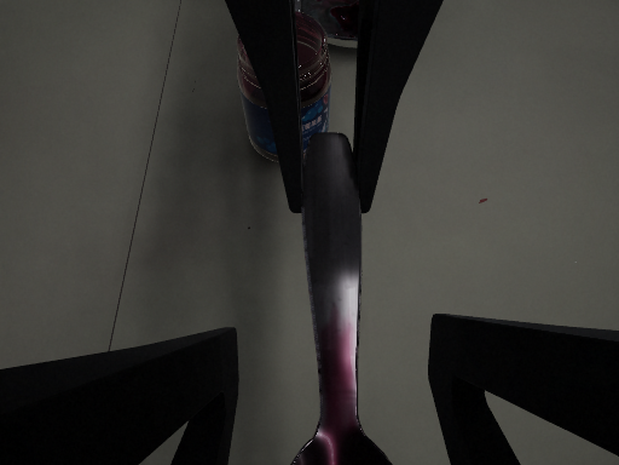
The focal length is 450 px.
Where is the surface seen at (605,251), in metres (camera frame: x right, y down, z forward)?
(0.186, 0.012, 0.282)

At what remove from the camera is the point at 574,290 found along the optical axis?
0.27 metres

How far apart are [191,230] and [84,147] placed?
0.11 metres

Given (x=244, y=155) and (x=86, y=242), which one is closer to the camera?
(x=86, y=242)

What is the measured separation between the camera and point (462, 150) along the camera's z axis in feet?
1.05

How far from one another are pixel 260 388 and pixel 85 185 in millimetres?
184

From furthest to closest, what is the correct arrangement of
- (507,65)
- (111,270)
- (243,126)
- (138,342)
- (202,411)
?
(507,65) → (243,126) → (111,270) → (138,342) → (202,411)

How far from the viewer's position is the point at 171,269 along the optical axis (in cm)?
27.9

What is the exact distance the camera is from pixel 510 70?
0.36 m

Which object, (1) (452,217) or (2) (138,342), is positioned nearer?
(2) (138,342)

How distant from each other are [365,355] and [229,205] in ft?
0.43

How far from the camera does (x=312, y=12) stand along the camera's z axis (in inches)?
15.33

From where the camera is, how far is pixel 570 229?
29.0 cm

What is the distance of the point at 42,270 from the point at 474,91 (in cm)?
32.9

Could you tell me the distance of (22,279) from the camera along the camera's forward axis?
0.28 metres

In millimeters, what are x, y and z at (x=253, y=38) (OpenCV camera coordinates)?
(-13, -45, 103)

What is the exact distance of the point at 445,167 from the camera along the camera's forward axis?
0.31m
